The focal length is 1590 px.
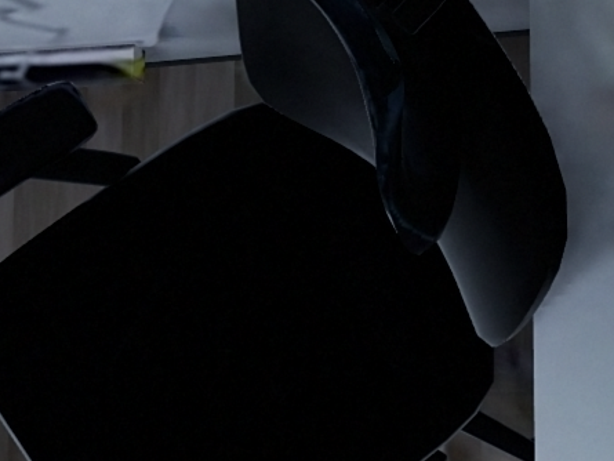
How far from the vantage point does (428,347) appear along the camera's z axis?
72.41 inches

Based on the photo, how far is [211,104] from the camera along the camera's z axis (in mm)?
2447

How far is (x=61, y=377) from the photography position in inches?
78.27

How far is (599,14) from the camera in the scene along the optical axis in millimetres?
1471

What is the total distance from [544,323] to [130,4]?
2.950ft

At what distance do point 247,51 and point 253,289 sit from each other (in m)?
0.284

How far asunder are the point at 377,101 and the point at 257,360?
67.4 centimetres

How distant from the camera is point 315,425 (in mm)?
1857

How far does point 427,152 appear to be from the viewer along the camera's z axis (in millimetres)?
1358

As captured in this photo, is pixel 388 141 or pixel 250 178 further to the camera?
pixel 250 178

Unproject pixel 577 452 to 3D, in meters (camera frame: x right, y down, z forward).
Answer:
(0.244, 0.200, 1.430)

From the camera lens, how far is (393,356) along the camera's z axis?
1.844 m

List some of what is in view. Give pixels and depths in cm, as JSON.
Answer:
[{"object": "black office chair", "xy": [272, 363], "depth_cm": 188.6}]

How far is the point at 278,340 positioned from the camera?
1.887 metres

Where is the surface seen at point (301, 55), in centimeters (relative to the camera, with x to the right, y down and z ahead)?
(-0.6, -18.9, 173.0)

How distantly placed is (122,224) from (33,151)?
0.620 ft

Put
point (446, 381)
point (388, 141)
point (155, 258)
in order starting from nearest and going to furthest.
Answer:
point (388, 141)
point (446, 381)
point (155, 258)
